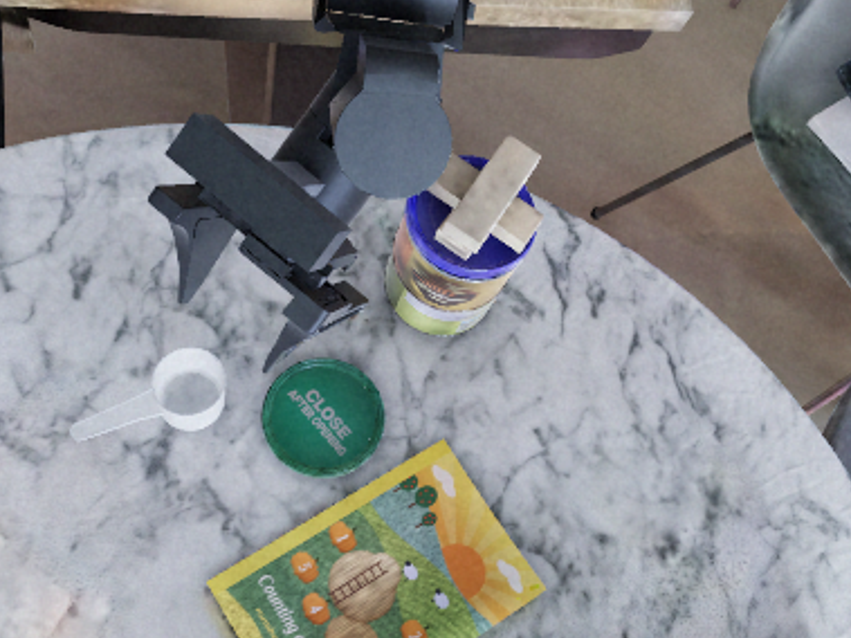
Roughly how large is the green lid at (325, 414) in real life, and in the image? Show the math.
Physical span ≈ 8.6 cm
Opposite edges: (280, 460), (365, 375)
Span in the image = √((365 - 280)² + (460 - 375)²) = 120 px
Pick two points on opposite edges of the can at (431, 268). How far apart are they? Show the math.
Physical span ≈ 7.8 cm
Opposite edges: (392, 253), (497, 294)
Span in the image = √((497 - 392)² + (294 - 253)²) = 113 px
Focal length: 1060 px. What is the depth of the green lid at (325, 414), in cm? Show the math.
Distance from the camera = focal length × physical span / span in the image = 1060 × 8.6 / 120 = 76.0 cm
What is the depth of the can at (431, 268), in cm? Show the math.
Distance from the camera = focal length × physical span / span in the image = 1060 × 7.8 / 113 = 73.2 cm
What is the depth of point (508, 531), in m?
0.771
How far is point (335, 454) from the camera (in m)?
0.751
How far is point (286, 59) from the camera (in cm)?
102.9
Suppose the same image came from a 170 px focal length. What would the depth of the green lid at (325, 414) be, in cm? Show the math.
Distance from the camera = focal length × physical span / span in the image = 170 × 8.6 / 120 = 12.2 cm
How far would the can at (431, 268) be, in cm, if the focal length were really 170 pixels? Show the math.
Distance from the camera = focal length × physical span / span in the image = 170 × 7.8 / 113 = 11.7 cm
